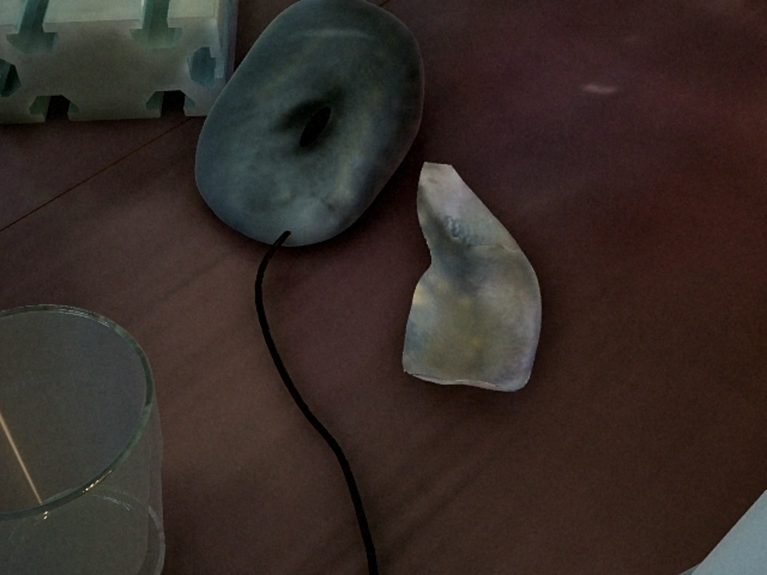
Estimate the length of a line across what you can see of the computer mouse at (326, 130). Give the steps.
Actual size ≈ 5.9 cm
Endpoints: (236, 69), (391, 175)
Size in the image = √((391 − 236)² + (175 − 69)²) = 188 px
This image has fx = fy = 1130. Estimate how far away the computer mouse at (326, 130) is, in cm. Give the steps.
Depth = focal length × actual size ÷ size in the image = 1130 × 5.9 ÷ 188 = 35.5 cm
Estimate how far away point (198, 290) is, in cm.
32.2
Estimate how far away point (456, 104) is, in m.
0.376
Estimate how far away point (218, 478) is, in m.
0.280
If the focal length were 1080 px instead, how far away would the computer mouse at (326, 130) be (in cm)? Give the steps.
Depth = focal length × actual size ÷ size in the image = 1080 × 5.9 ÷ 188 = 33.9 cm
